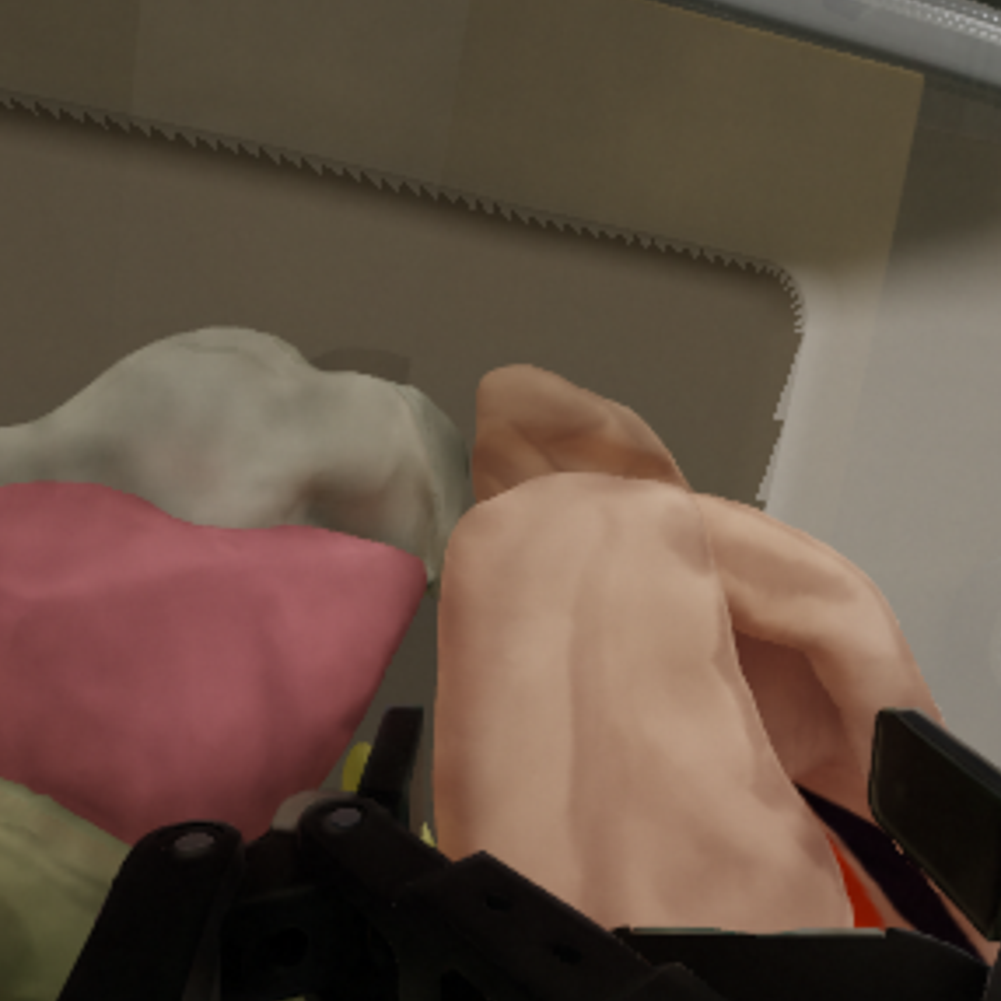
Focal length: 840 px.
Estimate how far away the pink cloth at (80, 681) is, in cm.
14.0
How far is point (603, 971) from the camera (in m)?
0.078
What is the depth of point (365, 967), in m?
0.108
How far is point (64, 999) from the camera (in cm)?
7.8
